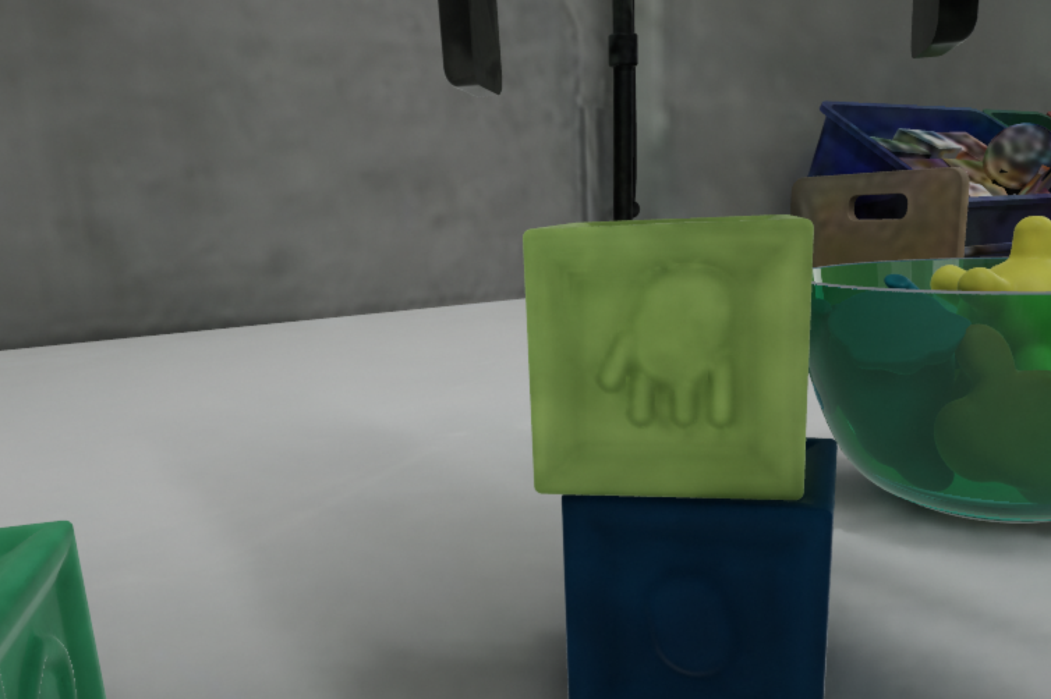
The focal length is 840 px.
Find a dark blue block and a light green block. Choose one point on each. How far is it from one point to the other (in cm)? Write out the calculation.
Dark blue block: pixel (689, 584), depth: about 17.1 cm
Light green block: pixel (718, 364), depth: about 16.0 cm
Offset in the image plane: about 4.4 cm
Depth offset = 17.1 - 16.0 = 1.1 cm
Distance = sqrt(offset in the image plane^2 + depth offset^2) = sqrt(4.4^2 + 1.1^2) = 4.5 cm
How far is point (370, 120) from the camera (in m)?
0.970
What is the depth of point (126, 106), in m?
0.840
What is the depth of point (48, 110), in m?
0.807
